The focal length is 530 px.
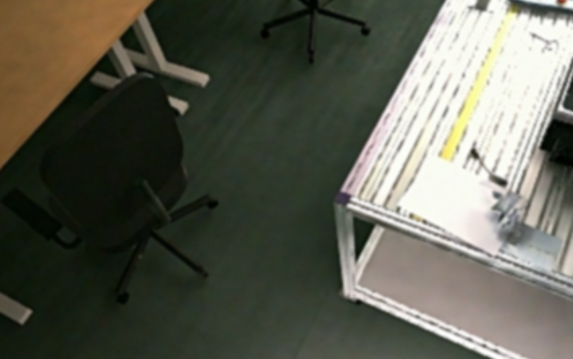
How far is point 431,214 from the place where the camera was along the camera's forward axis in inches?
57.58

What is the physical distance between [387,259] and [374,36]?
4.885ft

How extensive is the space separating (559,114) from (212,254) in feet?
5.172

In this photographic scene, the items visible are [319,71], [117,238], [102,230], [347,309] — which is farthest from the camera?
[319,71]

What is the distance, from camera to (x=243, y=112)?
2888 mm

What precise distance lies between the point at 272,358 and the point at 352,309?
0.384 meters

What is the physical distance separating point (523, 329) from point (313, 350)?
81.1cm

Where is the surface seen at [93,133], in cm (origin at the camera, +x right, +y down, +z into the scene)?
(-53.8, -12.7, 149.5)

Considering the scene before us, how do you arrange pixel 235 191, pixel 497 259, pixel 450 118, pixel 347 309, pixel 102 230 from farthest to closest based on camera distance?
pixel 235 191 > pixel 347 309 > pixel 102 230 > pixel 450 118 > pixel 497 259

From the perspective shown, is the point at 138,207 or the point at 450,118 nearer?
the point at 450,118

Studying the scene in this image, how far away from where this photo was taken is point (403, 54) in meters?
2.969

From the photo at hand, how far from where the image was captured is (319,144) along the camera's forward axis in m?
2.698

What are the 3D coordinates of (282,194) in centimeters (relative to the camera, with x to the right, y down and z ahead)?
(-1.9, 7.5, 256.1)

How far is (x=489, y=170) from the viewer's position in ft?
4.956

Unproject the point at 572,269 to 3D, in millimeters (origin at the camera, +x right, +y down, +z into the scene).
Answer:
(731, 230, 1325)

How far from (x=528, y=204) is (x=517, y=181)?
73 millimetres

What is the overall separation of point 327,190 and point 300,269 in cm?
42.9

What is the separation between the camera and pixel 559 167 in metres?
1.507

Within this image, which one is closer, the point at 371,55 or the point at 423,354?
the point at 423,354

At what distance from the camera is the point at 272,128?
9.181 ft

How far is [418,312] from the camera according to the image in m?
2.000

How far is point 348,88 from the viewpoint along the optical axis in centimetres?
288.4

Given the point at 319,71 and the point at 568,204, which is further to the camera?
the point at 319,71
